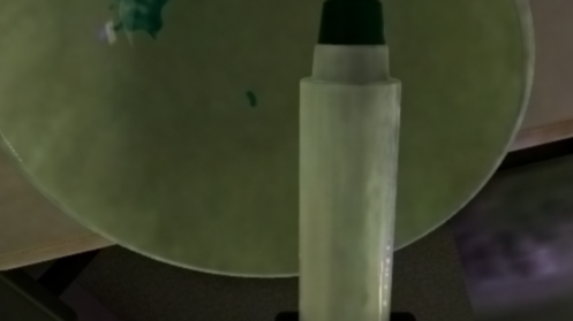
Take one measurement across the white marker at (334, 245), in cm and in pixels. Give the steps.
True size: about 1.7 cm
Endpoints: (298, 245), (392, 246)
Apparent size = sqrt((392 - 298)^2 + (246 - 245)^2) = 94 px
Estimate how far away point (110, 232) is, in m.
0.19
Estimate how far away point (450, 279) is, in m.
1.67
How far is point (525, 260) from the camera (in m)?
0.38
